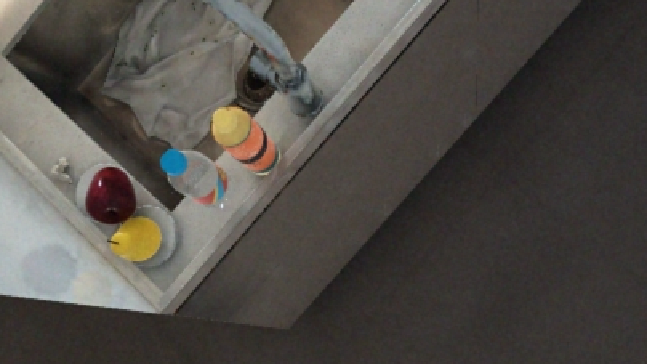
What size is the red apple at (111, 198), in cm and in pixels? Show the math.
True size ≈ 8.5 cm
Endpoints: (111, 166), (111, 226)
Apparent size = 226 − 166 = 60 px
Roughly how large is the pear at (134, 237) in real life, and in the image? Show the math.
True size ≈ 6.0 cm
Endpoints: (121, 225), (152, 255)
Apparent size = √((152 − 121)² + (255 − 225)²) = 43 px
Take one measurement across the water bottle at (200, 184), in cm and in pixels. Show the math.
True size ≈ 5.6 cm
Endpoints: (192, 199), (213, 162)
Apparent size = √((213 − 192)² + (199 − 162)²) = 43 px
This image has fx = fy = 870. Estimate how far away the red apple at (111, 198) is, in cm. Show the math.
Depth = focal length × true size ÷ apparent size = 870 × 8.5 ÷ 60 = 123.2 cm
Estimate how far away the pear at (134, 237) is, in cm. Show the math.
Depth = focal length × true size ÷ apparent size = 870 × 6.0 ÷ 43 = 121.4 cm
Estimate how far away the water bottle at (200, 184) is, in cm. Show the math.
Depth = focal length × true size ÷ apparent size = 870 × 5.6 ÷ 43 = 113.3 cm
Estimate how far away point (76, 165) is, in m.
1.322
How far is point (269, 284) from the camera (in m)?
1.573
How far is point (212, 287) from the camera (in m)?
1.305
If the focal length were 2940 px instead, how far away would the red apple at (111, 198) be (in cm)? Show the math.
Depth = focal length × true size ÷ apparent size = 2940 × 8.5 ÷ 60 = 416.5 cm
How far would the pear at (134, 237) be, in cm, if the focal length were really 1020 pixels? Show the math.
Depth = focal length × true size ÷ apparent size = 1020 × 6.0 ÷ 43 = 142.3 cm
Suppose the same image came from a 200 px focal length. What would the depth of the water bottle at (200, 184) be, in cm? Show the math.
Depth = focal length × true size ÷ apparent size = 200 × 5.6 ÷ 43 = 26.0 cm
